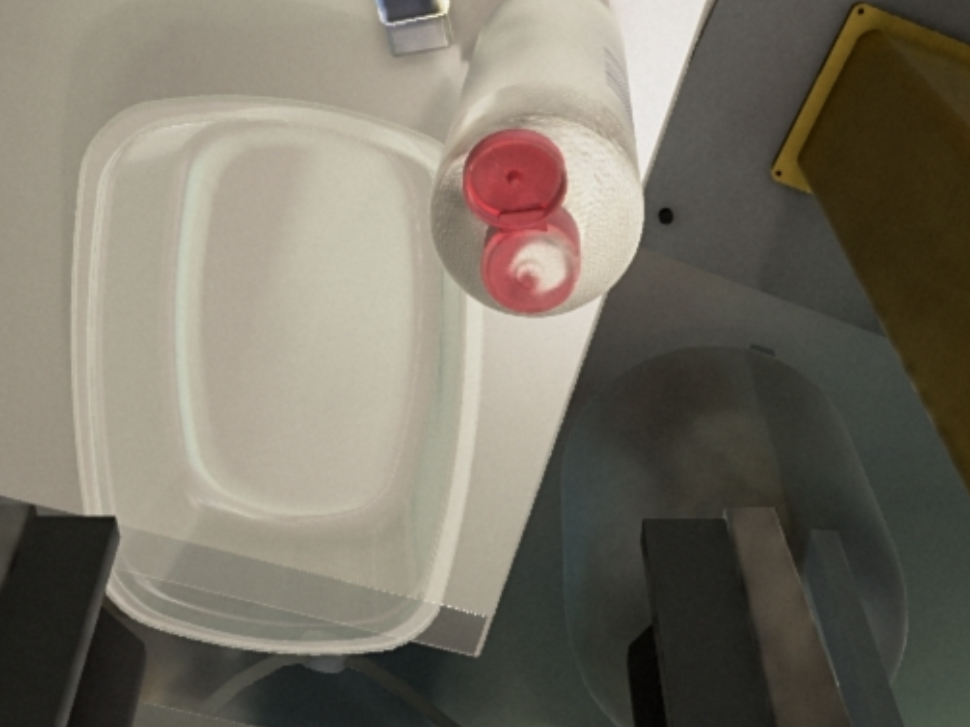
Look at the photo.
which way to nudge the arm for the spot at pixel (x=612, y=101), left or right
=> Right
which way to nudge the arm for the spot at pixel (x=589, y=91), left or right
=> Right
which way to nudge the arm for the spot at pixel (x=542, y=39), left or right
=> Right
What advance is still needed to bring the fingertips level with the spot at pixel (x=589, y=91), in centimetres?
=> Approx. 28.3 cm
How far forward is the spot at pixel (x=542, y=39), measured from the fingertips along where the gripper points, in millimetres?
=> Approx. 337 mm
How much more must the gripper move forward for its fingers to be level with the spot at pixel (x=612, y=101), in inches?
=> Approx. 11.4 in
